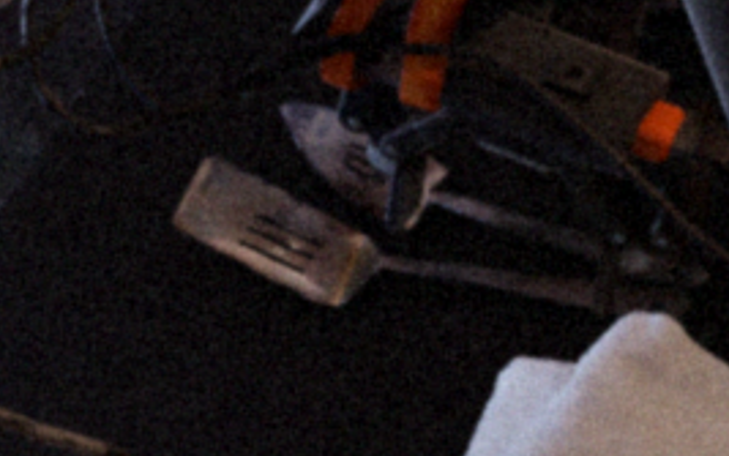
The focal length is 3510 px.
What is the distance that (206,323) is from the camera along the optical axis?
73.82 inches

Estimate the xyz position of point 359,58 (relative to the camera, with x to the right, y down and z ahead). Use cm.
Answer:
(-0.2, -6.1, 127.0)

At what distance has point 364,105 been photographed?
1404mm

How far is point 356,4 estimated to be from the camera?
126.7cm

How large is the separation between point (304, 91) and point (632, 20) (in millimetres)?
678

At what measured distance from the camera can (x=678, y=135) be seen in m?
1.246

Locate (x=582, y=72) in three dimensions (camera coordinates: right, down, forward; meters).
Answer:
(0.077, -0.055, 1.247)

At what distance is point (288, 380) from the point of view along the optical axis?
6.019ft

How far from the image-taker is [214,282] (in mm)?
1896

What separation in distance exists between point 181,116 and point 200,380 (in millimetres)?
605

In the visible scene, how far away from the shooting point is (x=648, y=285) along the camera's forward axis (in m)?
1.838

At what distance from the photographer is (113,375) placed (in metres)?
1.860

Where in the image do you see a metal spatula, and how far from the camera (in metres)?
[206, 206], 1.873 metres

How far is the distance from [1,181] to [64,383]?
0.605m
